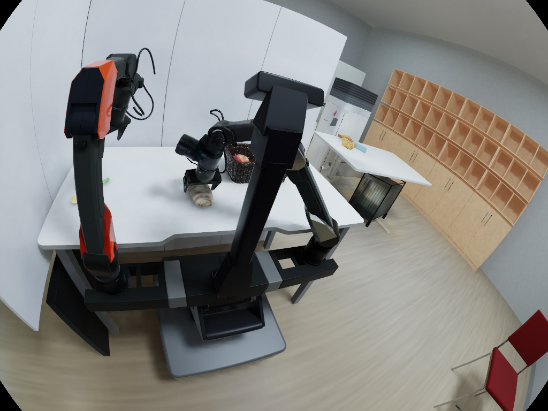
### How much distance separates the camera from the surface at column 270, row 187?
14.1 inches.

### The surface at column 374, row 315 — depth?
54.5 inches.

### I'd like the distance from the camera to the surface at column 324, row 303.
54.5 inches.

